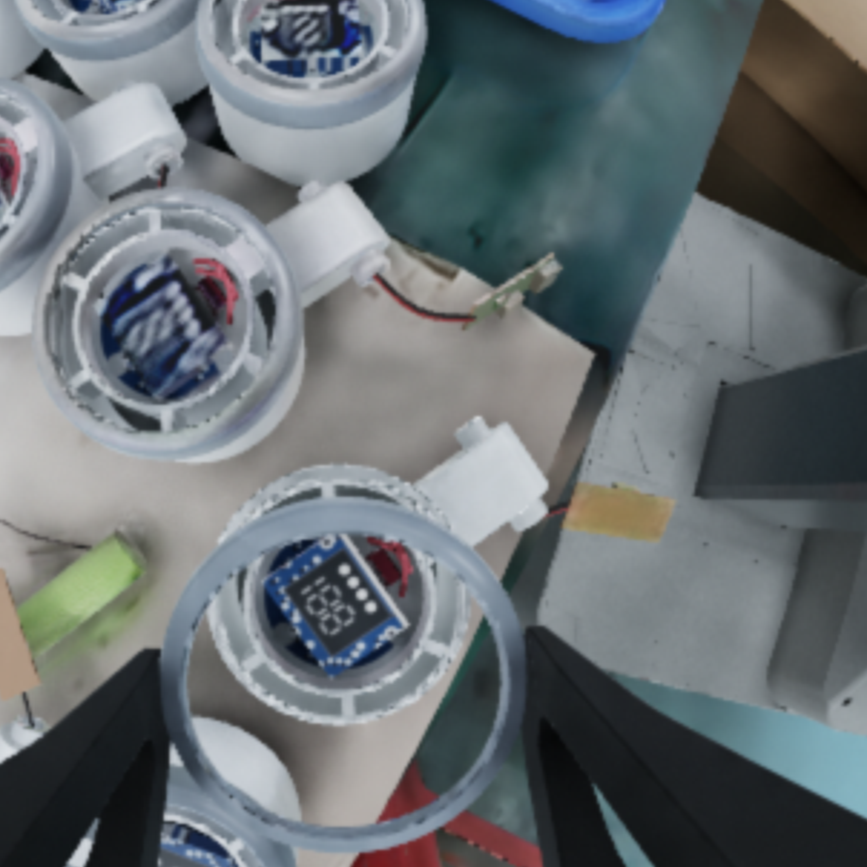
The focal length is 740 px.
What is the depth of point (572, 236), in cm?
21.5
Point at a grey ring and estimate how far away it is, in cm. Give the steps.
Location: (259, 822)
Edges: (161, 674), (524, 674)
Span in pixels = 524 - 161 = 363 px
True span ≈ 5.6 cm
Distance from the camera = focal length · true span / span in pixels = 740 · 5.6 / 363 = 11.4 cm
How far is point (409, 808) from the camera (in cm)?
74.2
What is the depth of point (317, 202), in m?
0.17
